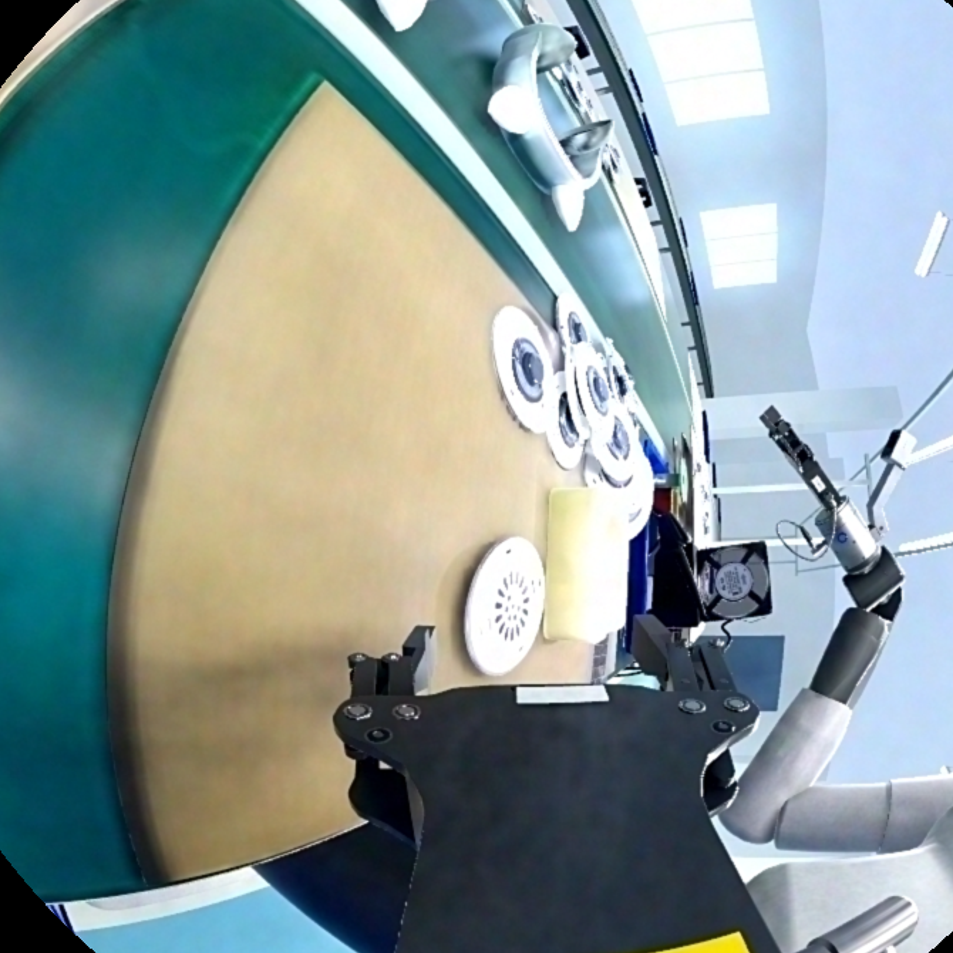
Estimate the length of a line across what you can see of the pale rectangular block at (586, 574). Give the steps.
Physical size ≈ 11.9 cm
Edge pixels: (583, 642), (590, 486)
Size in the image = √((590 - 583)² + (642 - 486)²) = 156 px
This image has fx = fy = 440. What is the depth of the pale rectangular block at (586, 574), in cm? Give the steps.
Depth = focal length × physical size / size in the image = 440 × 11.9 / 156 = 33.6 cm
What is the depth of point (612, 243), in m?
0.678
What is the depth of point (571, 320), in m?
0.408
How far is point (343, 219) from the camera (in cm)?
16.5
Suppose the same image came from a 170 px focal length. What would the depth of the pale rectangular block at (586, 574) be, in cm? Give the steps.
Depth = focal length × physical size / size in the image = 170 × 11.9 / 156 = 13.0 cm
